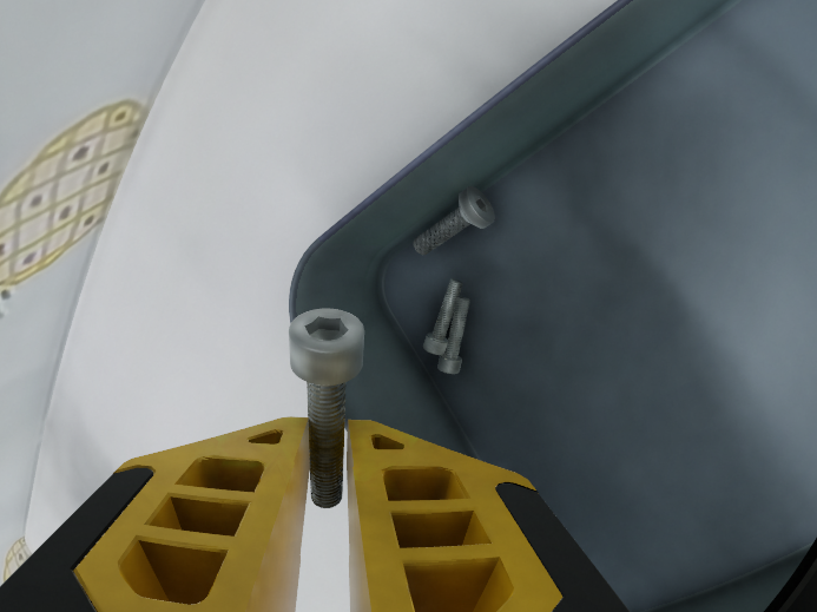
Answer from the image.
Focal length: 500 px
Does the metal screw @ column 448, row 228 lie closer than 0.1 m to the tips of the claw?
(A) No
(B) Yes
B
